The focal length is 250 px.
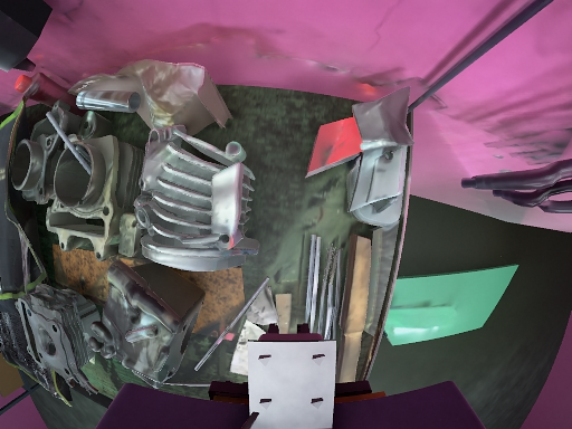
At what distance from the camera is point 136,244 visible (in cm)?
21.5

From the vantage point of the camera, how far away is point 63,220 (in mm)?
216

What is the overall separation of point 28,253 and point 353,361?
0.507 meters

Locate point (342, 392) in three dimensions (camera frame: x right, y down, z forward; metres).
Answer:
(0.023, 0.074, 0.083)

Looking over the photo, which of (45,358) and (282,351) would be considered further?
(45,358)

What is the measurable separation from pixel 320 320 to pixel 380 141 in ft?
0.652

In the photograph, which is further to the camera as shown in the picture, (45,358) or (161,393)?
(45,358)

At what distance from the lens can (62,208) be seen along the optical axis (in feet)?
0.629

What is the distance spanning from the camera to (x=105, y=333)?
0.512ft

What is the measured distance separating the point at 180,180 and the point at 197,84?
7.6 cm

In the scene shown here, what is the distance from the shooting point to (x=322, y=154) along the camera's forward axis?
0.224 m

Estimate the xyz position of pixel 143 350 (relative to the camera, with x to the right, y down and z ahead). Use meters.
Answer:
(-0.113, 0.108, 0.153)

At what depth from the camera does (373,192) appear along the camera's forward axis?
0.729 ft

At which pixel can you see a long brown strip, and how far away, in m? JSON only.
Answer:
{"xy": [368, 251], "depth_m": 0.234}

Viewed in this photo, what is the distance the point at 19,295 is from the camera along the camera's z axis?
0.765 feet

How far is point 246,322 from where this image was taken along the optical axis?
0.858 ft

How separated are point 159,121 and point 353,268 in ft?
0.814

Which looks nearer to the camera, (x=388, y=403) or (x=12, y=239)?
(x=388, y=403)
